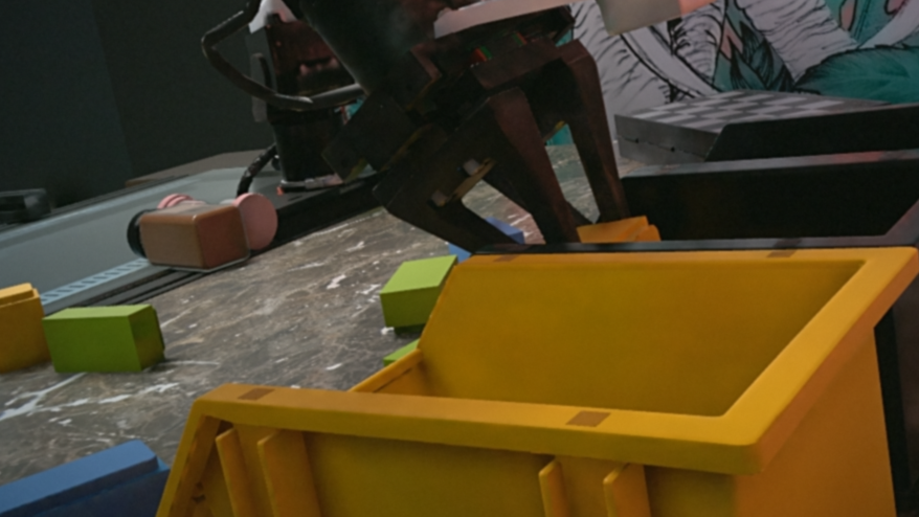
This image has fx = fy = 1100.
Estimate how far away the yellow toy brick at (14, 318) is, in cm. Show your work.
Real size ≈ 4.8 cm
Edges: (6, 289), (28, 367)
Size in the image = √((28 - 6)² + (367 - 289)²) = 81 px
Depth = focal length · real size / size in the image = 1100 · 4.8 / 81 = 65.2 cm
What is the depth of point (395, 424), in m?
0.23
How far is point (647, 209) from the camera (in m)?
0.44
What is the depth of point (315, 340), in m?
0.58
